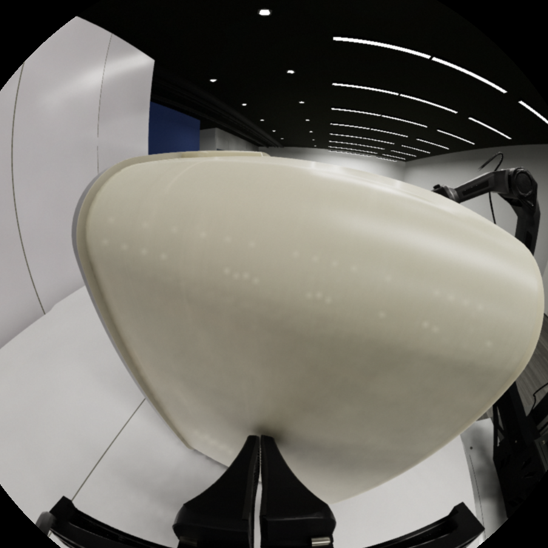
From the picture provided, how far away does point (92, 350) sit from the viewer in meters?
0.40

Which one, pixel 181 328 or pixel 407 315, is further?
pixel 181 328

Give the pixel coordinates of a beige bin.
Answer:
[236, 271]

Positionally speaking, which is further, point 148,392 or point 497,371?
point 148,392

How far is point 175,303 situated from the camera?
7.7 centimetres

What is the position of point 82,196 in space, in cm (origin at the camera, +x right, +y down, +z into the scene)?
(-10.9, -4.7, 9.4)

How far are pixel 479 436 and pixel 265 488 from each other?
698 millimetres

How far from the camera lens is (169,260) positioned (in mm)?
70

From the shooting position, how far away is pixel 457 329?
0.04m

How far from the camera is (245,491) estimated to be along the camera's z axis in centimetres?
5.5

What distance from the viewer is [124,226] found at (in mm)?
78

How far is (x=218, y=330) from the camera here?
0.07 meters

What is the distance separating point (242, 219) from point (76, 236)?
10.3 centimetres

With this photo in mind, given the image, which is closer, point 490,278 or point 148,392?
point 490,278

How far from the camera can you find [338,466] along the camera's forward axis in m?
0.09

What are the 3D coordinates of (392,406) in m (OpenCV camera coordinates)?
(0.039, 0.042, 0.058)

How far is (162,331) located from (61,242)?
2.883ft

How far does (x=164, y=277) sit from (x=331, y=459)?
0.391 feet
